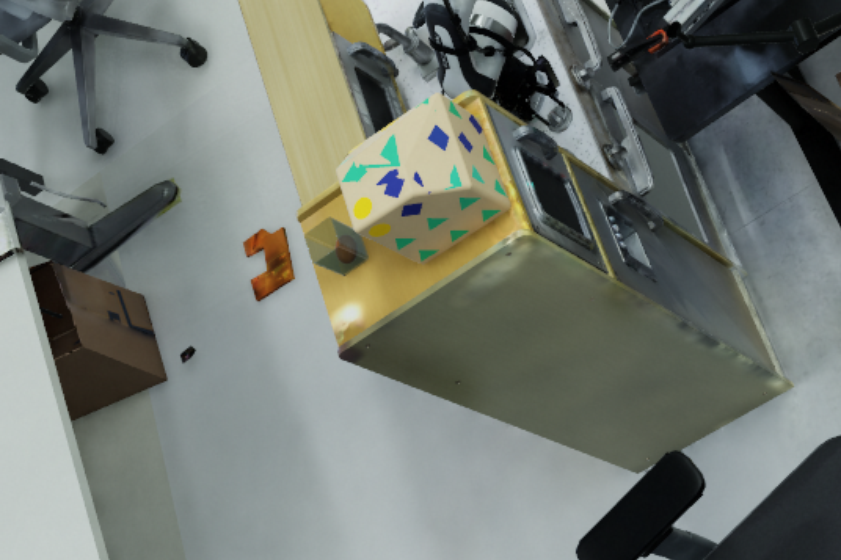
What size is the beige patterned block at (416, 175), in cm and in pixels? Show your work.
Physical size ≈ 20.8 cm
Opposite edges: (384, 127), (460, 241)
Size in the image = √((460 - 384)² + (241 - 127)²) = 137 px
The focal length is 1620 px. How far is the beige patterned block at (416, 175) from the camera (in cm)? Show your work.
Distance = focal length × physical size / size in the image = 1620 × 20.8 / 137 = 246.0 cm
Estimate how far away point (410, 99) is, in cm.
322.8
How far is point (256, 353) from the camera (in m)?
4.09
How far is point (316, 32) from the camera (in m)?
2.81
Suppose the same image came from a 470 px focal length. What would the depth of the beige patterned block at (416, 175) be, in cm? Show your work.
Distance = focal length × physical size / size in the image = 470 × 20.8 / 137 = 71.4 cm
